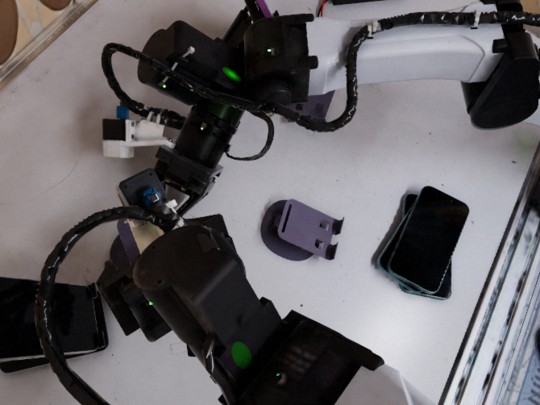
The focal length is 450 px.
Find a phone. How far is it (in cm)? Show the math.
Pixel: (415, 248)
Endpoints: (403, 228), (454, 251)
Size in the image = sqrt((454 - 403)**2 + (251 - 228)**2) = 56 px
Real size ~ 7.2 cm
Distance from the camera = focal length * real size / size in the image = 450 * 7.2 / 56 = 57.9 cm
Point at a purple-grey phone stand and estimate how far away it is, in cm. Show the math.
Pixel: (284, 237)
Endpoints: (262, 219), (337, 246)
Size in the image = sqrt((337 - 262)**2 + (246 - 219)**2) = 80 px
Real size ~ 10.4 cm
Distance from the camera = focal length * real size / size in the image = 450 * 10.4 / 80 = 58.5 cm
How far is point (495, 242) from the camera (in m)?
0.656
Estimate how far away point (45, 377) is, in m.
0.494
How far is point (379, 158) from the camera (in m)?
0.667
